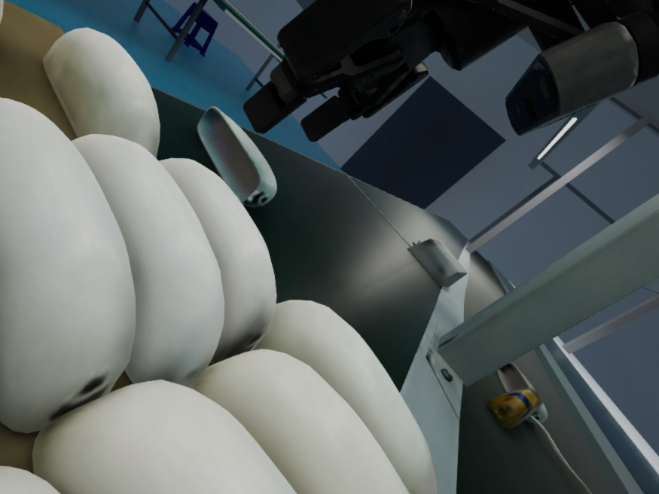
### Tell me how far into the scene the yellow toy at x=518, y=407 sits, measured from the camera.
Its depth is about 14.8 inches.

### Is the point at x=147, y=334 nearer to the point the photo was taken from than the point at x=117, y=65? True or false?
true

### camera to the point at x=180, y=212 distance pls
3.7 inches from the camera.

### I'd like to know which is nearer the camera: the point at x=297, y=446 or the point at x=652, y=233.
The point at x=297, y=446 sits closer.

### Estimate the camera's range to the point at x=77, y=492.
2.1 inches, roughly.

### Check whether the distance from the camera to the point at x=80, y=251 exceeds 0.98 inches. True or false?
true

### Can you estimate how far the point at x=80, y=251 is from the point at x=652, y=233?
It comes to 13.4 inches.

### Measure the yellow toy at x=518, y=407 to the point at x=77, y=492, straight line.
About 16.2 inches.

